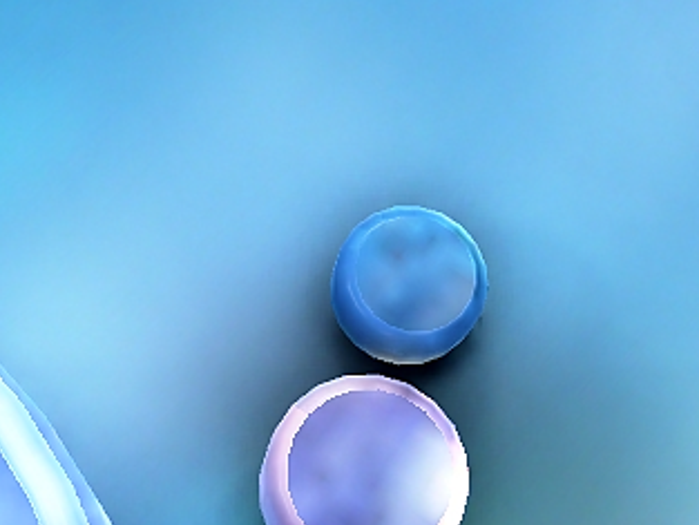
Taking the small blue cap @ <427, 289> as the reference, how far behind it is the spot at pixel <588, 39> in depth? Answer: 3.5 centimetres.
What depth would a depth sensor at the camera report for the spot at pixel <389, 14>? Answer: Roughly 23.2 centimetres.
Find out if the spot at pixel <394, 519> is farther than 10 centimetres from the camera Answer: Yes
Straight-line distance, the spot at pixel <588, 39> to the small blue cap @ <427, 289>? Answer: About 6.8 centimetres, straight-line.
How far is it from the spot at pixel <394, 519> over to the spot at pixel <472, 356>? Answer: Looks like 4.3 centimetres.
